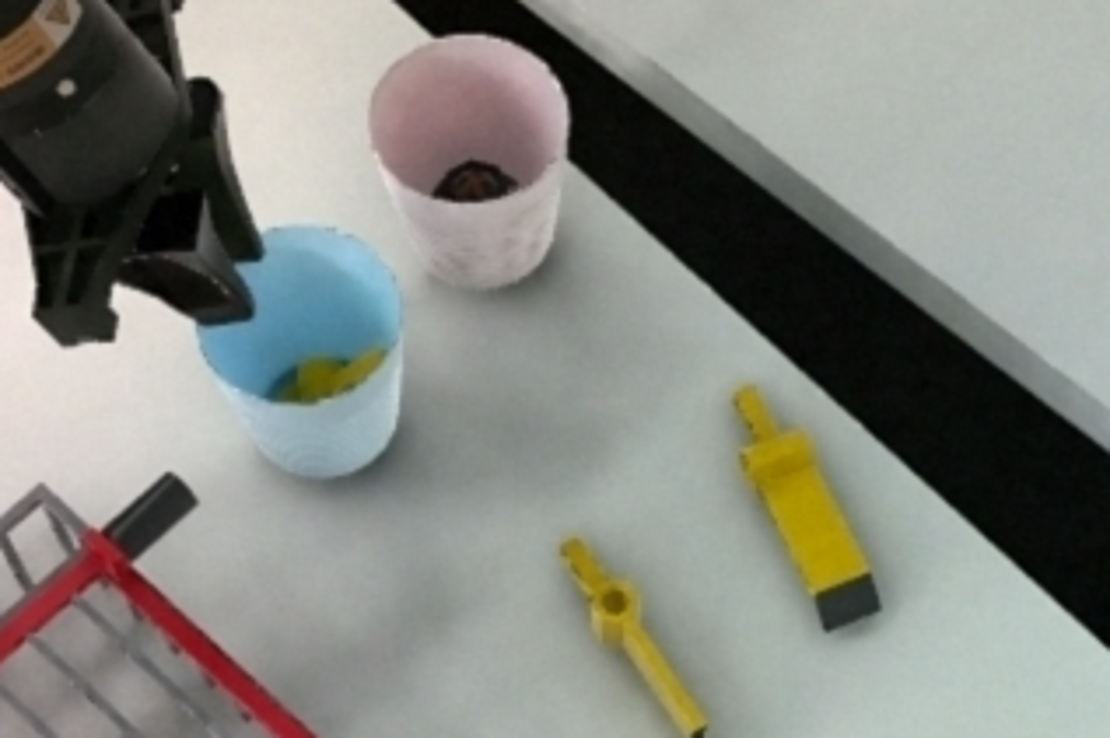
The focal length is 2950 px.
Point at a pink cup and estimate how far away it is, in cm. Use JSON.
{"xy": [456, 243], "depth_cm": 113.6}
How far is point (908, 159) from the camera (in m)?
1.22
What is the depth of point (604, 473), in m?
1.16
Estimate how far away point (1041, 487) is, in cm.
200.2
